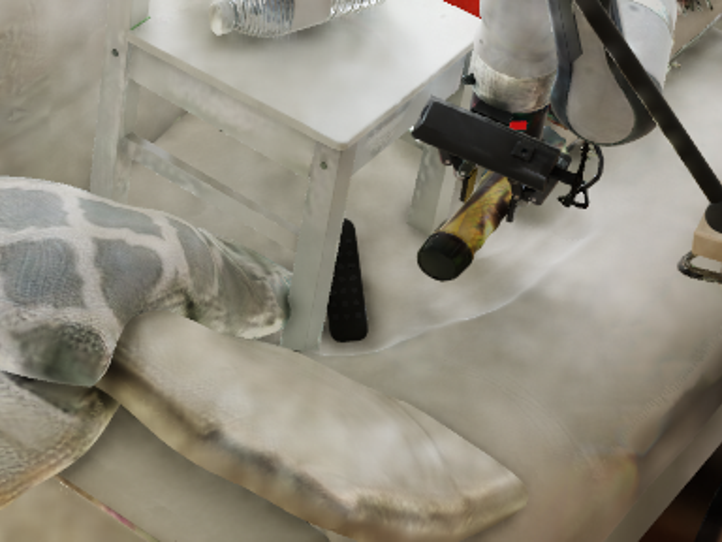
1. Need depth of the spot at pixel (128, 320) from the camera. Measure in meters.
roughly 2.23 metres
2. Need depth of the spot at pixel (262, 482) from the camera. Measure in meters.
roughly 2.10 metres
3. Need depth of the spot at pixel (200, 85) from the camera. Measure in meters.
roughly 2.41 metres
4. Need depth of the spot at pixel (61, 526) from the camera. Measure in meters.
roughly 2.30 metres
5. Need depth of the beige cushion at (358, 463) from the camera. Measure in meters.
roughly 2.14 metres
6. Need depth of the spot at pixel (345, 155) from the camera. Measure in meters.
roughly 2.35 metres
